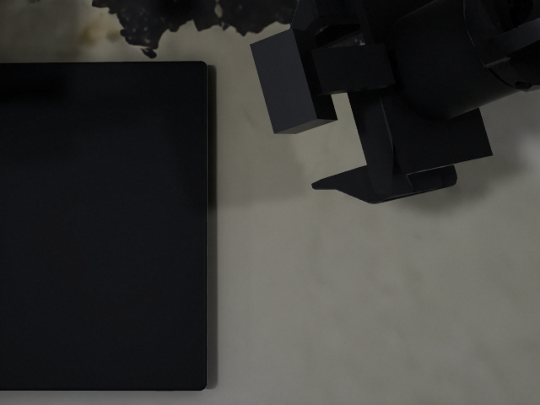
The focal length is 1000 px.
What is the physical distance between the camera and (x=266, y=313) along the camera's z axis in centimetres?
64.5

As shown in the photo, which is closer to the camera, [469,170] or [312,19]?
[312,19]

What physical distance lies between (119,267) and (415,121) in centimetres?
23.1

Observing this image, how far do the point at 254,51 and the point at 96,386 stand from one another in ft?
0.902

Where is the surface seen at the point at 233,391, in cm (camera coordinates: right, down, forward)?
(-2.4, 12.2, 64.3)

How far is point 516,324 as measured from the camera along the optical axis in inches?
25.13

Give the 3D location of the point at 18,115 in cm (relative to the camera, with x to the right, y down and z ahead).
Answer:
(-16.1, -5.6, 64.0)

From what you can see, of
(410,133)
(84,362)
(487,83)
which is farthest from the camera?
(84,362)

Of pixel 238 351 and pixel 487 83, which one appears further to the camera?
pixel 238 351

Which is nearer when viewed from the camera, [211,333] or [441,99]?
[441,99]

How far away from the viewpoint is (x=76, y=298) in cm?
63.0

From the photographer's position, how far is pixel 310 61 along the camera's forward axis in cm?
44.2

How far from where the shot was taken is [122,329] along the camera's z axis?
2.060 feet

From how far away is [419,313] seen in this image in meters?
0.641

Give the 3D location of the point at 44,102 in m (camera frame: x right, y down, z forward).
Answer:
(-0.145, -0.064, 0.640)

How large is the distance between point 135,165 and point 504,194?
0.238m

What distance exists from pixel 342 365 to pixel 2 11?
0.323 metres

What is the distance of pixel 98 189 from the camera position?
2.082 ft

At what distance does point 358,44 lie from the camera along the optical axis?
652 millimetres

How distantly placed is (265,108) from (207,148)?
0.049 m

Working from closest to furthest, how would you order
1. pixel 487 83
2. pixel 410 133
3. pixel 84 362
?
1. pixel 487 83
2. pixel 410 133
3. pixel 84 362

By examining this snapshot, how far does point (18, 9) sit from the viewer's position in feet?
2.174

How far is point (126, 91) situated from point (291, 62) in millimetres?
223
